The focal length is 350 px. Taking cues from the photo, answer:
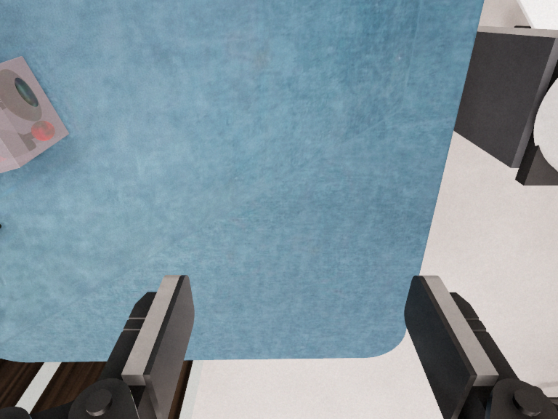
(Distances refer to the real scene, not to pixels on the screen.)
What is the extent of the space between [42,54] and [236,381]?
1.74m

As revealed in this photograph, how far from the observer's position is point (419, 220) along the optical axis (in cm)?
44.7

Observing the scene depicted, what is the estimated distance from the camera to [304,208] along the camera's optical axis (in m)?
0.44

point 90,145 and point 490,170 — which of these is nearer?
point 90,145

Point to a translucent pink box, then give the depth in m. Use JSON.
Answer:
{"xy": [35, 120], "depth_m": 0.354}

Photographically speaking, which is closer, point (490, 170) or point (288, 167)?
point (288, 167)

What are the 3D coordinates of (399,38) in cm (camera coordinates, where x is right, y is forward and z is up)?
(12.0, 34.3, 17.0)

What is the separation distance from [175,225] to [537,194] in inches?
52.16

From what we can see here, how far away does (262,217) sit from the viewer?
44.4 cm

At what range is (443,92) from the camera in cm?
36.9

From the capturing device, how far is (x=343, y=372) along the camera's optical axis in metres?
1.72

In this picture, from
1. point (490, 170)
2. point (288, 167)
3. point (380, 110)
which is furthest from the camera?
point (490, 170)

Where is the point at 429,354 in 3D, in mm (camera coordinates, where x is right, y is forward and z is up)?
(44, 101, -42)

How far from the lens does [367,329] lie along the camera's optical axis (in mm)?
545

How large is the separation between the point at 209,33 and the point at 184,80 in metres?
0.05

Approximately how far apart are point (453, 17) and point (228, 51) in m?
0.22

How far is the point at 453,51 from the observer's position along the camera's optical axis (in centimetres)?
34.9

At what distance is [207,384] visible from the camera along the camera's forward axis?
176.2cm
